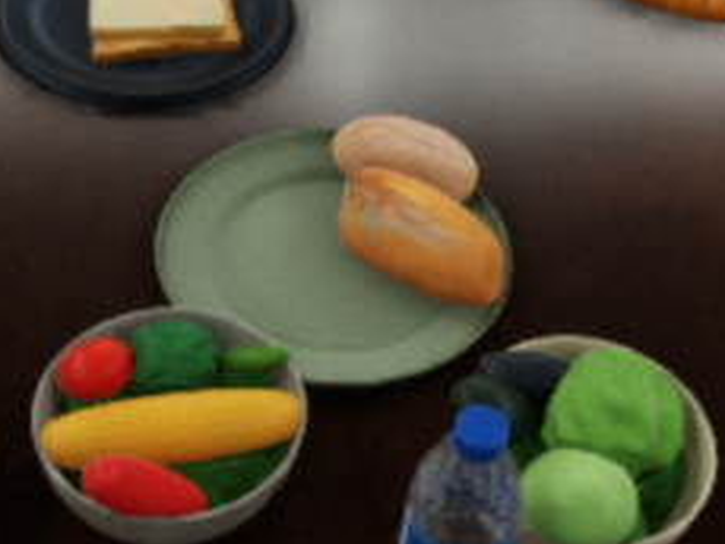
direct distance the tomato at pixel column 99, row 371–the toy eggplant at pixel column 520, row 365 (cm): 26.9
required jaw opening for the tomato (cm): 4.6
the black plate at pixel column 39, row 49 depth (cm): 131.8
